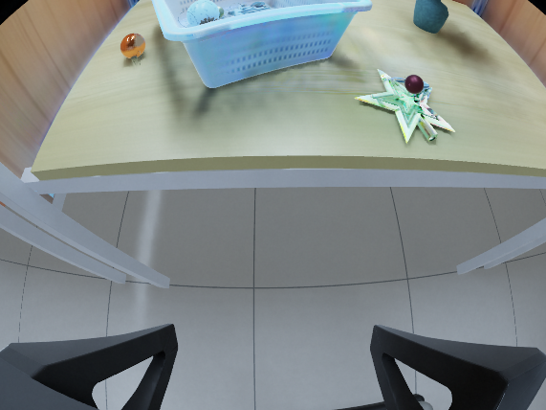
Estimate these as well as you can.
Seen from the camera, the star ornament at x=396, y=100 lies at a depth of 30.5 centimetres.
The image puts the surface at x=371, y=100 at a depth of 30.4 centimetres.
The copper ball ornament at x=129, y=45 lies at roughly 34.2 centimetres from the camera.
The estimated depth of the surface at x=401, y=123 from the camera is 28.8 centimetres.
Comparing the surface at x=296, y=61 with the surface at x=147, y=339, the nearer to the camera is the surface at x=147, y=339.
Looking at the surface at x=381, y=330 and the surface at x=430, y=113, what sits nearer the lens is the surface at x=381, y=330.
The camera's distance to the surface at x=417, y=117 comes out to 29.0 centimetres.
